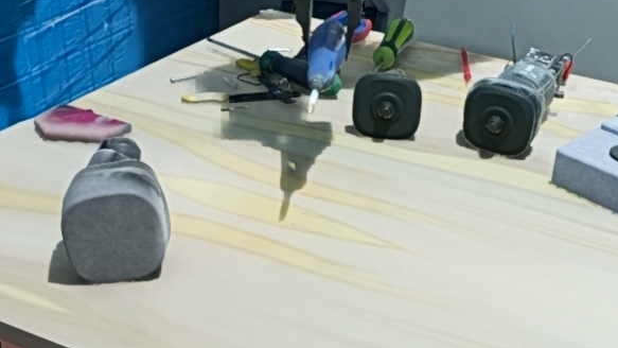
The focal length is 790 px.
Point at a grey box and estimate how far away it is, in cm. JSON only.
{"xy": [605, 166], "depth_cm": 71.8}
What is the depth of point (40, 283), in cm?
57.2
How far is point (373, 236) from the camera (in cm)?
65.9
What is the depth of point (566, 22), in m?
1.669
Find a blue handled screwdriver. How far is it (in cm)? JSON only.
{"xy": [333, 41], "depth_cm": 70.5}
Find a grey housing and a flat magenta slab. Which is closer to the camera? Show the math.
Grey housing: at (118, 208), depth ≈ 55.9 cm
Flat magenta slab: at (101, 129), depth ≈ 76.9 cm
Comparison: 55.9 < 76.9
Answer: grey housing
